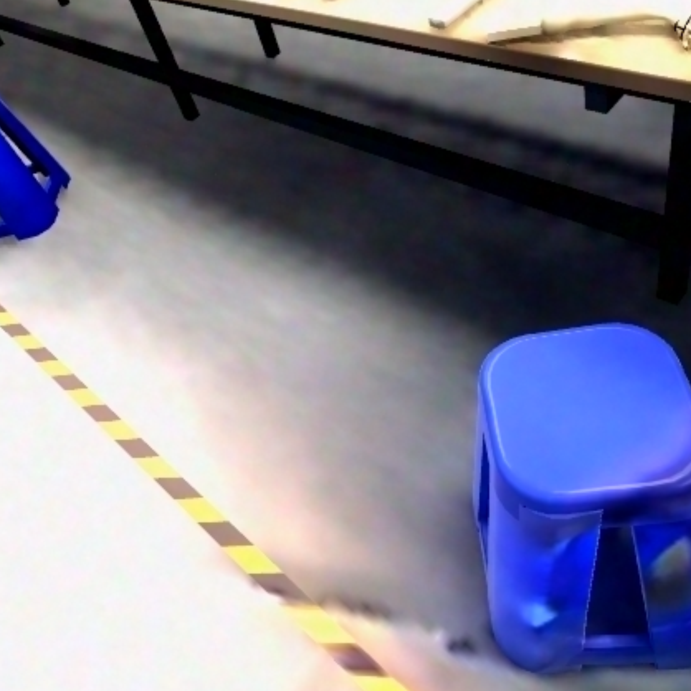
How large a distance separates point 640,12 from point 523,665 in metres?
0.902

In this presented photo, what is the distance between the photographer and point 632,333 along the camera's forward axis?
91.4 centimetres

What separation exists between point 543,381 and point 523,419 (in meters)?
0.060

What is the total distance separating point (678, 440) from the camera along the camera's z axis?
82.1 cm

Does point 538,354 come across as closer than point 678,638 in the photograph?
Yes

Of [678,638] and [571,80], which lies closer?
[678,638]

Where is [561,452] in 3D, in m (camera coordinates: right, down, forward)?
(0.241, 0.115, 0.844)

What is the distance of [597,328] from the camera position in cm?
93.0

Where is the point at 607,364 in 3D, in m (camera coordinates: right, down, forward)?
(0.316, 0.018, 0.898)

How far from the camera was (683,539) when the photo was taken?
85.9cm

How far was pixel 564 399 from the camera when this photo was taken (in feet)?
2.899

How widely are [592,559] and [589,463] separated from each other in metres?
0.135

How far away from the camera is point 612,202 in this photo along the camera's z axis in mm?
1396

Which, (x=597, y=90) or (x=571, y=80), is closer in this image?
(x=597, y=90)

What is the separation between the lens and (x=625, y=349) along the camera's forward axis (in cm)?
90.3

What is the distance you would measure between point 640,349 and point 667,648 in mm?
428

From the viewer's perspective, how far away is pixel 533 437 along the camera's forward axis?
862mm
